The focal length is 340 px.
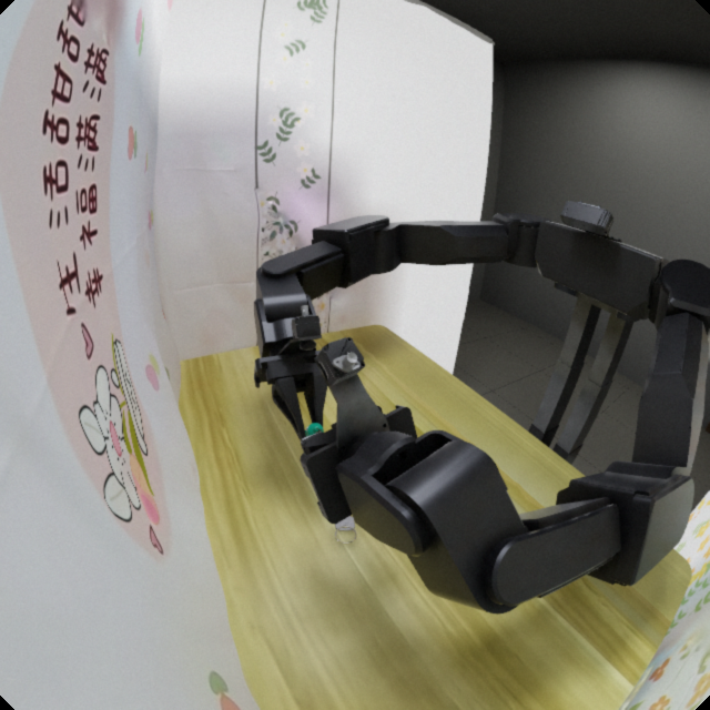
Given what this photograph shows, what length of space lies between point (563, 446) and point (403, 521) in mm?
785

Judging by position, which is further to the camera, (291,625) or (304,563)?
(304,563)

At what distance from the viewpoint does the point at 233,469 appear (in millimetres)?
482

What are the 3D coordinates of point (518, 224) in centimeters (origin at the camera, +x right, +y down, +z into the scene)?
(34.7, -27.6, 62.4)

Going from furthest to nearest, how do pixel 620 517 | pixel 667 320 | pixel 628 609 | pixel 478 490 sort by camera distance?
pixel 667 320, pixel 628 609, pixel 620 517, pixel 478 490

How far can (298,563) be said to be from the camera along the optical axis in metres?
0.36

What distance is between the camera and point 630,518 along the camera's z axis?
0.614ft

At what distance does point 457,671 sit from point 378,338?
0.78 metres

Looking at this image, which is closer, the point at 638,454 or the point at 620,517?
the point at 620,517

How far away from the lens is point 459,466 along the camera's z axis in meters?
0.18

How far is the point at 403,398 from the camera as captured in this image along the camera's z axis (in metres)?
0.68

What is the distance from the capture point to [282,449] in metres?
0.53

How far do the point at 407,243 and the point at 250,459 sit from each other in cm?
51.4

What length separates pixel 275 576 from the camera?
33.6cm

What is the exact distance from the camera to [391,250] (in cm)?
63.4

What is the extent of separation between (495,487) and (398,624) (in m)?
0.24

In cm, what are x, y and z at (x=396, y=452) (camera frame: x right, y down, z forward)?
(2.7, 6.4, 21.5)

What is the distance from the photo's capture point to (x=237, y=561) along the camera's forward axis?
13.62 inches

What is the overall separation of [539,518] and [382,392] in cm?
51.8

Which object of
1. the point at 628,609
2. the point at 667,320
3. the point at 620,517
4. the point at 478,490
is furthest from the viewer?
the point at 667,320

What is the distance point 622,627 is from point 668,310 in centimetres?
45.2

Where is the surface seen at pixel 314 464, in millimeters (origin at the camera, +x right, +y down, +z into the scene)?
(-30, 80, 240)
